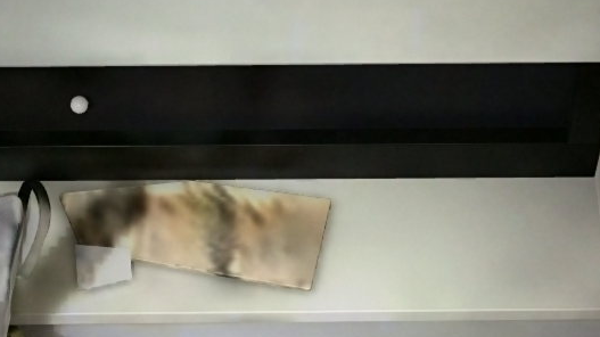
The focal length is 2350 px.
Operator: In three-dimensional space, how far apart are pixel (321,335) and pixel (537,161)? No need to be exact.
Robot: 1 ft
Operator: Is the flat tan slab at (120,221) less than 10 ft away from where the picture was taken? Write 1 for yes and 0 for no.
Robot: 1
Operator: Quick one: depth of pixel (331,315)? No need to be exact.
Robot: 8 ft
